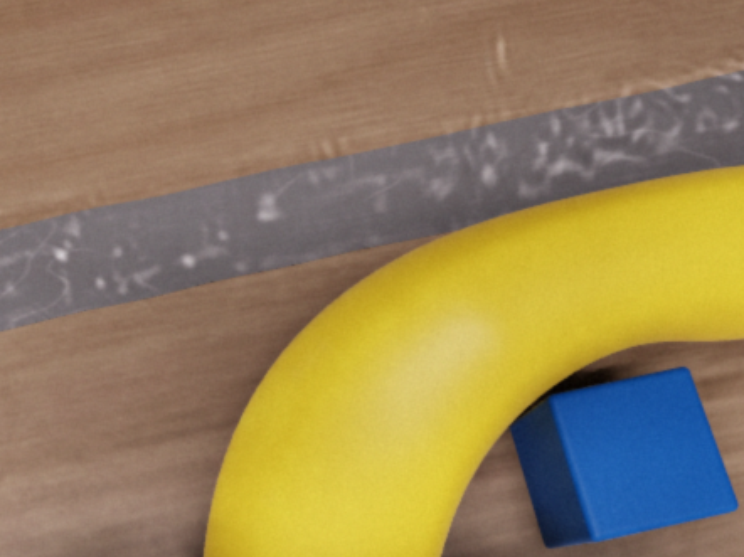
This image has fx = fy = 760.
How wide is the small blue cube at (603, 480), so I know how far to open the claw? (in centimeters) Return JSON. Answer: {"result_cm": 3.3}
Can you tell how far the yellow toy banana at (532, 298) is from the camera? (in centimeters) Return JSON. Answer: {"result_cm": 12.1}
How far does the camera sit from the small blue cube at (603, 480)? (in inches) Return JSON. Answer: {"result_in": 4.9}
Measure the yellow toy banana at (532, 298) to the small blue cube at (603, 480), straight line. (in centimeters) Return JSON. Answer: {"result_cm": 3.2}
